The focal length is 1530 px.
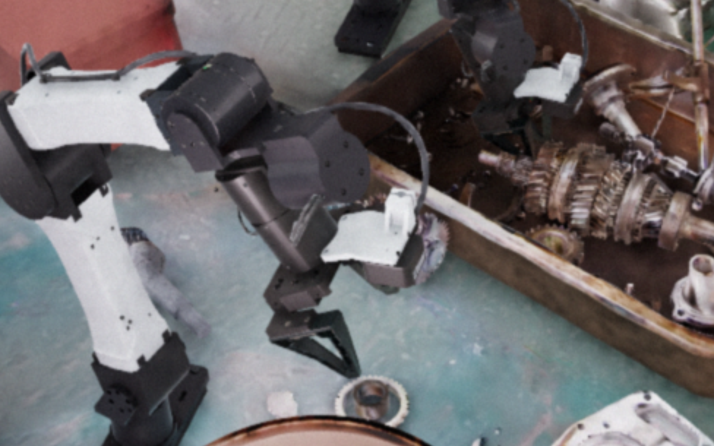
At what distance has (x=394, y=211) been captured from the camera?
123.7 centimetres

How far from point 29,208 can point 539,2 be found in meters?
0.92

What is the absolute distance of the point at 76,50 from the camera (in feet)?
5.94

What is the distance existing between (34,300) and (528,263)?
58.3 cm

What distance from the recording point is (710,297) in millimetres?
1722

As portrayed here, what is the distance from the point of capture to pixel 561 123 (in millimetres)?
2004

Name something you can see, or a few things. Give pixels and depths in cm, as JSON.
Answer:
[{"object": "bearing retainer flange", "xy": [700, 306], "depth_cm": 172.9}, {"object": "steel gear shaft", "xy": [603, 184], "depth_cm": 178.1}, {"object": "metal shift mechanism", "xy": [682, 76], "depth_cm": 187.8}]

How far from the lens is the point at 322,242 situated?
1.26 metres

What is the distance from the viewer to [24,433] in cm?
168.2

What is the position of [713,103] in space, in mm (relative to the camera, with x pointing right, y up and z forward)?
(462, 155, 1953)

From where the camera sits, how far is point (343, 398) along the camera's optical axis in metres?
1.68

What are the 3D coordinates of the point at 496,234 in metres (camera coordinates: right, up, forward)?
(0.157, -0.013, 1.717)

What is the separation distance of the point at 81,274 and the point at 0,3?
1.808 feet

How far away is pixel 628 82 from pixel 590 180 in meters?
0.27

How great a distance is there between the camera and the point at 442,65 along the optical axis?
79.88 inches
